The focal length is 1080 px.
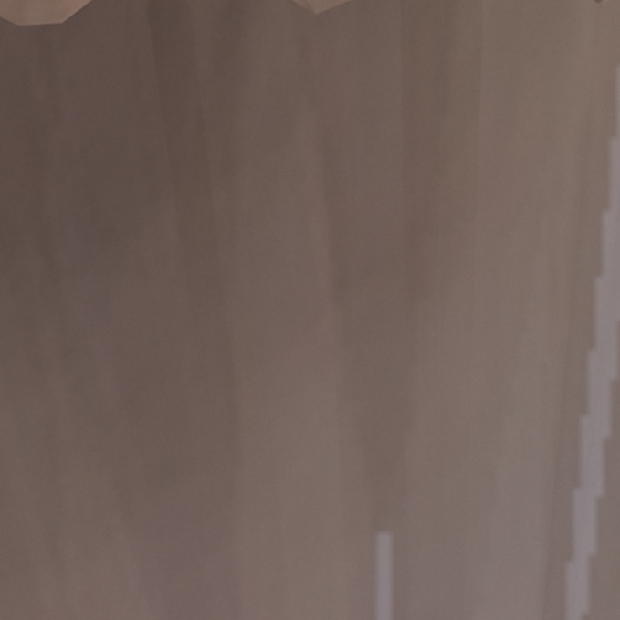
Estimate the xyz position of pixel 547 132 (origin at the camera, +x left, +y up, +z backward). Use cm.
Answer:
(-0.6, 0.5, -2.8)

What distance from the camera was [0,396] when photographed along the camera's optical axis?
3.1 centimetres

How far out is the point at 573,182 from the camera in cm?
2.9

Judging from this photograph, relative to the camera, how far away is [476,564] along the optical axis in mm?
36

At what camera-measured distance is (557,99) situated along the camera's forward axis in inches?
1.08

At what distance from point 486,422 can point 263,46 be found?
0.013 meters

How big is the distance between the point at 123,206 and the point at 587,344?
0.014 meters

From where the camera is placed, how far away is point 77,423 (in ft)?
0.104

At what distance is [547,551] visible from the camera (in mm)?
36

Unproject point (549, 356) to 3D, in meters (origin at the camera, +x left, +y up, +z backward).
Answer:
(-0.007, -0.001, -0.032)

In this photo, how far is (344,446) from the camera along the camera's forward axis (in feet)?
0.108

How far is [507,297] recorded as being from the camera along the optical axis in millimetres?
30

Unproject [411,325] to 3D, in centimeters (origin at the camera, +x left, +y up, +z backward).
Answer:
(-0.3, 0.0, -3.1)

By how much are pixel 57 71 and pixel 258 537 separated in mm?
16

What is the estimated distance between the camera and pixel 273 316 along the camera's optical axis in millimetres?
30
